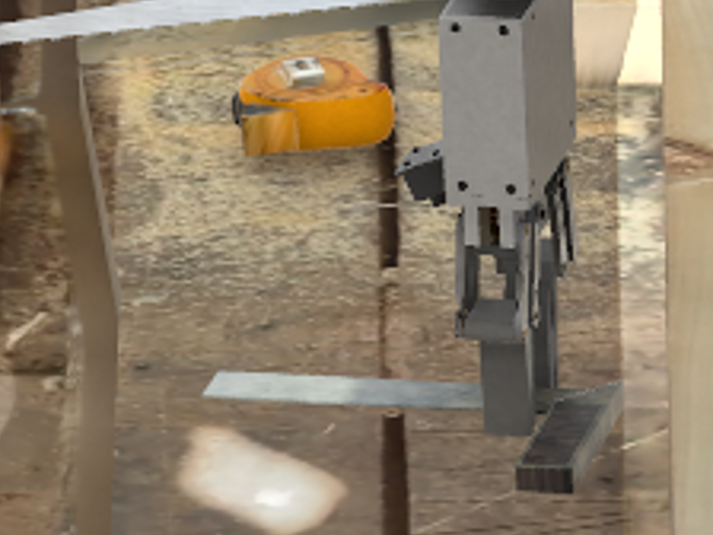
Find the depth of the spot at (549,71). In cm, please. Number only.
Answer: 373
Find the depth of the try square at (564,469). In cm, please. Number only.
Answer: 372
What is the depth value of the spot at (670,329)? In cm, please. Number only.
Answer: 380
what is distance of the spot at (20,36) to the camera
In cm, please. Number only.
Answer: 431
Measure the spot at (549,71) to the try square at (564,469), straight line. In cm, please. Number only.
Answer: 18
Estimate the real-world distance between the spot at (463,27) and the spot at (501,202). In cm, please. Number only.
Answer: 9
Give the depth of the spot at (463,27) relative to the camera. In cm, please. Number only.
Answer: 369
